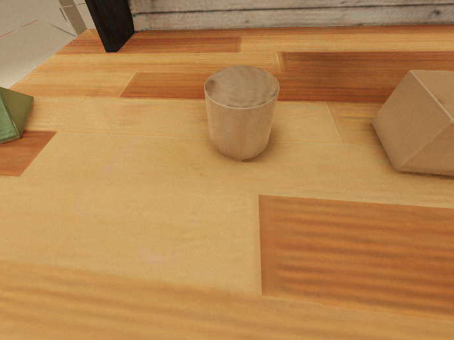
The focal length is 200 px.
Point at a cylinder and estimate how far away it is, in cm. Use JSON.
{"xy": [234, 111], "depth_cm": 6.8}
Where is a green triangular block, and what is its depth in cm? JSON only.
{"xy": [2, 118], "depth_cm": 10.4}
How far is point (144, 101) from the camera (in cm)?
12.2
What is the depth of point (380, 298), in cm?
5.6
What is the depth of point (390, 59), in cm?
13.6
